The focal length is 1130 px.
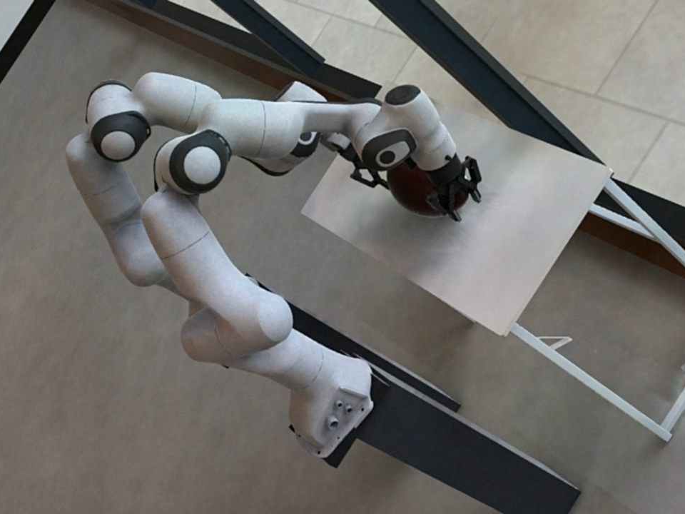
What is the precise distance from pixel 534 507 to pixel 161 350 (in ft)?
6.519

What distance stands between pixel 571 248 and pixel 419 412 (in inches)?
39.01

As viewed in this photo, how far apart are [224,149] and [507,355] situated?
1.411m

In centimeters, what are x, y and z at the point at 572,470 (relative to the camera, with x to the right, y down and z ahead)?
(59.1, 54.9, 290.1)

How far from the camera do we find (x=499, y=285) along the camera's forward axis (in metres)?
2.343

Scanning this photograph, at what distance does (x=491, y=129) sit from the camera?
2568 mm

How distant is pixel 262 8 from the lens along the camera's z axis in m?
4.111

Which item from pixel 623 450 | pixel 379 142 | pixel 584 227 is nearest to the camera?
pixel 379 142

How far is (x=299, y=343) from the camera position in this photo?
2.246m

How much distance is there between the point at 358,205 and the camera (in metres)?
2.767

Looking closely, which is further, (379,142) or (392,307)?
(392,307)

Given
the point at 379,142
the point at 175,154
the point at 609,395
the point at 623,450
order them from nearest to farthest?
the point at 175,154 < the point at 379,142 < the point at 609,395 < the point at 623,450

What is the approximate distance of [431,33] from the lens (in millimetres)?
2638

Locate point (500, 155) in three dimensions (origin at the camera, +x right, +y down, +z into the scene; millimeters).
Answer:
(351, -226, 2512)

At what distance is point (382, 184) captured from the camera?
2.619 meters

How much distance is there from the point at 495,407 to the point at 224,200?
5.782 feet

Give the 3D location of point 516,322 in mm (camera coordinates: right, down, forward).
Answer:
(501, 187, 3244)

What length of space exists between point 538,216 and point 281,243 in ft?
6.264

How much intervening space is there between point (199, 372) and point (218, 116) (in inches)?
85.16

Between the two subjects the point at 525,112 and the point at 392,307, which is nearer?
the point at 525,112

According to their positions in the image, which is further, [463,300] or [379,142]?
[463,300]

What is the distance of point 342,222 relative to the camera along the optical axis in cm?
278.0

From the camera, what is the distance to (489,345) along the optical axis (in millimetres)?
3274
